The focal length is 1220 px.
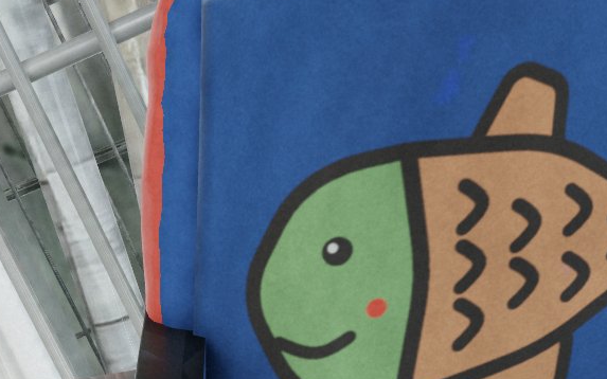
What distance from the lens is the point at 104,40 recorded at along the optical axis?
0.24 m

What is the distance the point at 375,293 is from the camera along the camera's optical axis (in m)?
0.13

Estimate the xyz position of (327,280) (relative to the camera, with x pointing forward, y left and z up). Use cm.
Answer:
(13.3, -0.3, -1.0)

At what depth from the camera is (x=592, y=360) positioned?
0.14 meters

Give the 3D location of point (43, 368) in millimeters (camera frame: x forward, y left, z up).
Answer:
(711, 153, -106)

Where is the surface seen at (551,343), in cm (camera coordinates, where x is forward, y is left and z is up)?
(13.4, -2.7, -1.7)

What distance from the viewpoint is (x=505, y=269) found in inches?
5.23

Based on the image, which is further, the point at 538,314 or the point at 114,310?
the point at 114,310

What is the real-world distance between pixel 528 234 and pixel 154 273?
4.3cm

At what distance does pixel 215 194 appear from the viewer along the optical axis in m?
0.14

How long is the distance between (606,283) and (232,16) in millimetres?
51

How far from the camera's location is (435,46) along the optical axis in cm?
12.6

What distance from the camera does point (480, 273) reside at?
133 millimetres

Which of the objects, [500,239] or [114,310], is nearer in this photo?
[500,239]

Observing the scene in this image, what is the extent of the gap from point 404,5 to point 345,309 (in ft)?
0.11

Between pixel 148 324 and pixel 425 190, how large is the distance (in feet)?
0.12

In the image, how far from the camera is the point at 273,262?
0.443ft

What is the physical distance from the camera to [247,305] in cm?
13.6

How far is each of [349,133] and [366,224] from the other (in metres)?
0.01

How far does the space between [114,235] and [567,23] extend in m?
0.73
